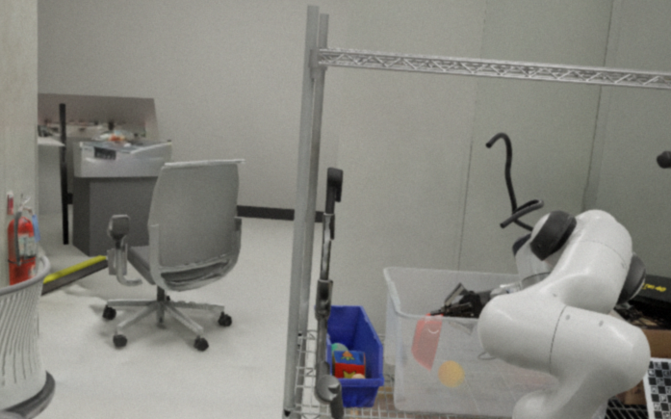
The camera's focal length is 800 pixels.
Depth estimate for the point at <631, 6>, please.
A. 9.0 feet
B. 5.2 feet

A

Compared to the point at <28, 301>, how much farther from the lens is the point at <666, 227>?
A. 2.0 feet
B. 1.0 feet

A

Checking: how far is the point at <631, 6> from the point at <644, 122>?
A. 0.9 feet
B. 1.9 feet
C. 0.6 feet
D. 1.3 feet

D

